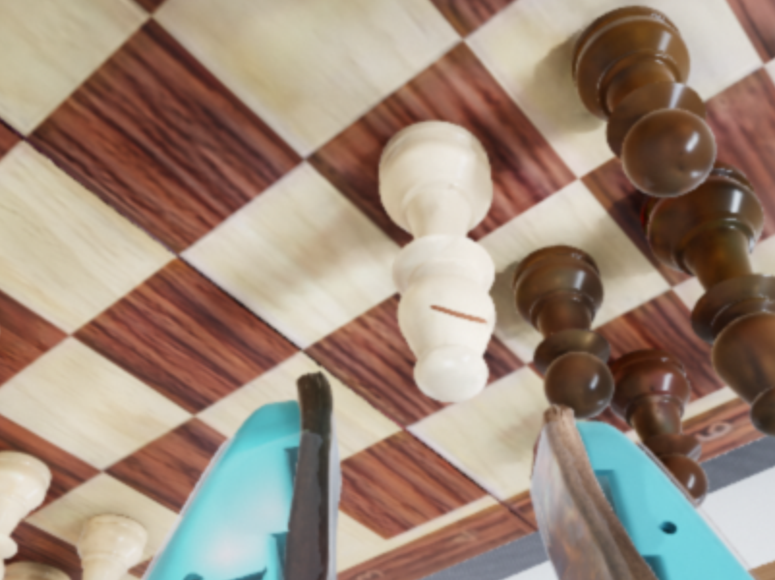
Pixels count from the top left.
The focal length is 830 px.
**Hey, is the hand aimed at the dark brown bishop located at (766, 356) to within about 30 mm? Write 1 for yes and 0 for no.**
0

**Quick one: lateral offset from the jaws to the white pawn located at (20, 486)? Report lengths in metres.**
I'd say 0.077 m to the left.

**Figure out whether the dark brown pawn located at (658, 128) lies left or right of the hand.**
Right.

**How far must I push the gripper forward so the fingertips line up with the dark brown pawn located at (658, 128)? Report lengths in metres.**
Around 0.020 m forward.

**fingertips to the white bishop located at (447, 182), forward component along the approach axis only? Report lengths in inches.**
Approximately 1.4 in.

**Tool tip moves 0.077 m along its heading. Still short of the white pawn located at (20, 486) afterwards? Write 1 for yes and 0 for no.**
0

